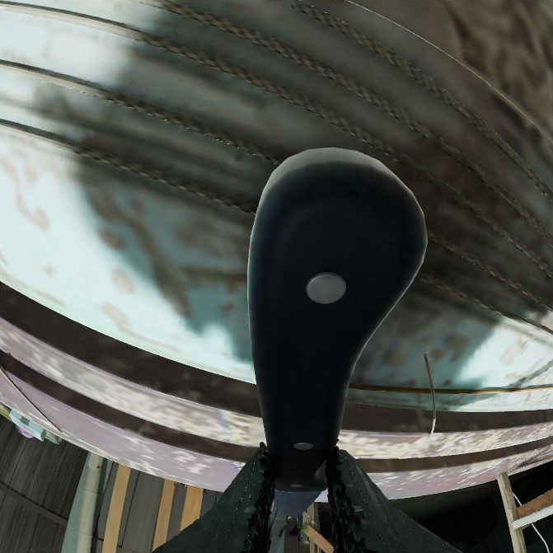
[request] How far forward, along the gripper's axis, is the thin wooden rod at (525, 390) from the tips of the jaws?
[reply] About 0.020m along the axis.
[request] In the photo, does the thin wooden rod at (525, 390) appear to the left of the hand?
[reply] No
